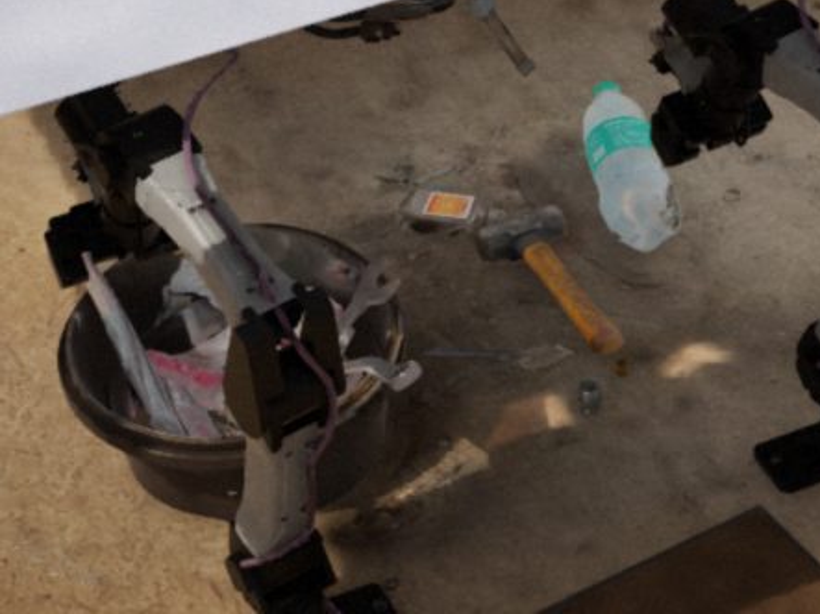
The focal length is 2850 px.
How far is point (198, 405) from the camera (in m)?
3.042
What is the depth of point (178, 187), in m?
2.518
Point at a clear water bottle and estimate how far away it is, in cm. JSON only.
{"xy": [619, 161], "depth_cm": 326.8}
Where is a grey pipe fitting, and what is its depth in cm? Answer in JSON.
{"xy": [591, 398], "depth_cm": 301.5}
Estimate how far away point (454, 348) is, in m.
3.126
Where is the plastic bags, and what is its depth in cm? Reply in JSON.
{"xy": [200, 376], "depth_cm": 299.9}
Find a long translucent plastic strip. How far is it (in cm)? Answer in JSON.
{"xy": [149, 380], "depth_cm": 297.7}
